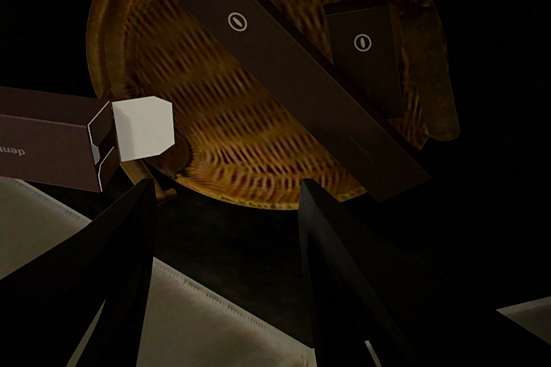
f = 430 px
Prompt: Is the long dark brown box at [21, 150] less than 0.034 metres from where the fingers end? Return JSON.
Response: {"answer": false}

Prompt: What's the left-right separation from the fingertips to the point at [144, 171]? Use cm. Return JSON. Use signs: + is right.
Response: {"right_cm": -5.9}

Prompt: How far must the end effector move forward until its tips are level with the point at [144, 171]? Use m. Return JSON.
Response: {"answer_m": 0.138}

